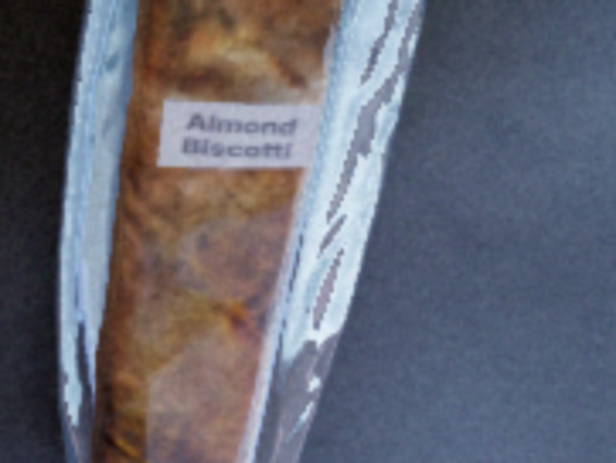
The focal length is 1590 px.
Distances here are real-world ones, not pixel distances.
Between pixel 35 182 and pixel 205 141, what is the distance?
1.52 inches

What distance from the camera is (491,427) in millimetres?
277

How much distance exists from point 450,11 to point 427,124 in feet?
0.060

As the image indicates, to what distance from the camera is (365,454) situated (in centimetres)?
27.7

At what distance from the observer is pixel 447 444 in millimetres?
278

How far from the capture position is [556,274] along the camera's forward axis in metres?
0.257

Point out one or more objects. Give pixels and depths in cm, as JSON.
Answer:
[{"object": "wrapped snack bar", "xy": [243, 107], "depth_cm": 20.1}]

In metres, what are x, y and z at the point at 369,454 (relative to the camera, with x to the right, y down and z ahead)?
(0.011, 0.039, 0.277)

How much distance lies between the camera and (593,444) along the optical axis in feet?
0.930

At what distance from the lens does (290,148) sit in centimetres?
20.6

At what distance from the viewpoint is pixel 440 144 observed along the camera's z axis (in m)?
0.238

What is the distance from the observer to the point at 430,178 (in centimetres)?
24.2

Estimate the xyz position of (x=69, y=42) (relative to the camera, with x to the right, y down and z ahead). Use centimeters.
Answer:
(-3.3, -2.6, 21.8)
